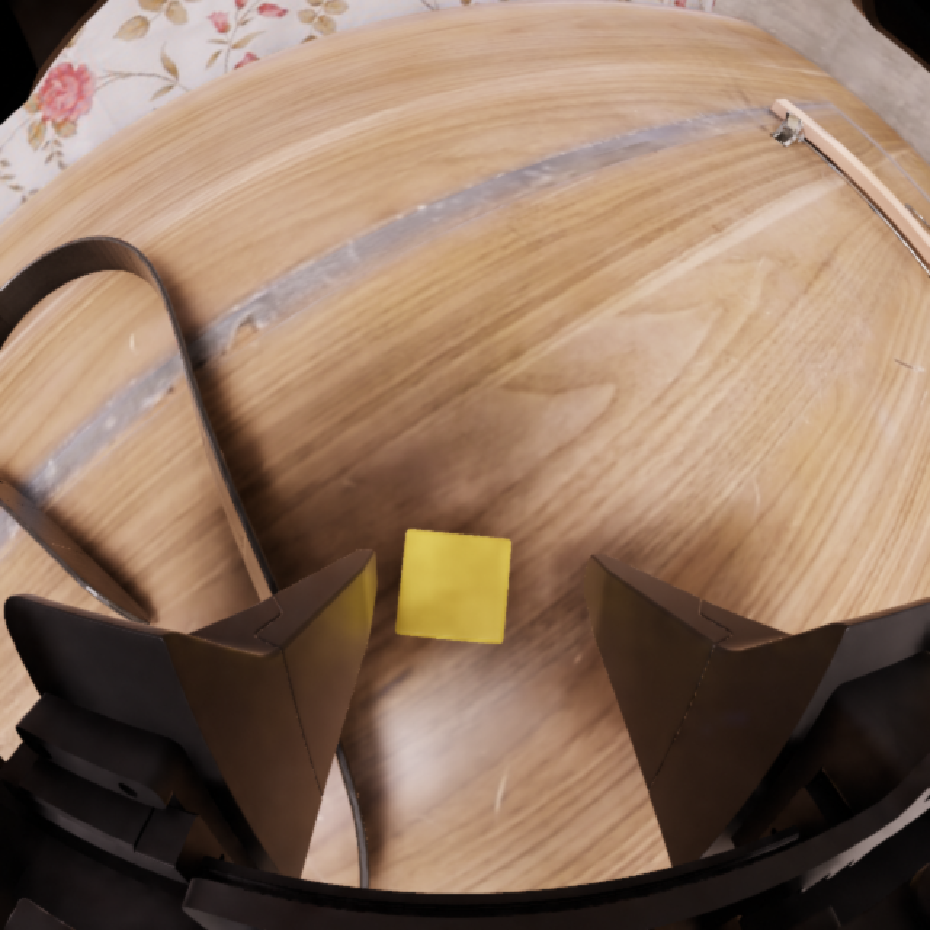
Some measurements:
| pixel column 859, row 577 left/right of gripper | Right |
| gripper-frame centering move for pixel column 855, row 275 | Right 232 millimeters, up 113 millimeters |
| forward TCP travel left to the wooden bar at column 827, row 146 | 180 millimeters |
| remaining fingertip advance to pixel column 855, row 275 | 107 millimeters |
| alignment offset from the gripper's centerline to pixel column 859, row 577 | Right 157 millimeters, down 25 millimeters |
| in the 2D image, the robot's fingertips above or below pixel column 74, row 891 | Above |
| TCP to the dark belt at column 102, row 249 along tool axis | 75 millimeters |
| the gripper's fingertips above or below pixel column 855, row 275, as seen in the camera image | Below |
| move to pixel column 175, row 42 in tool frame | Left 211 millimeters, up 301 millimeters, forward 163 millimeters |
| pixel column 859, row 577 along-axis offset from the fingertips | 15 millimeters |
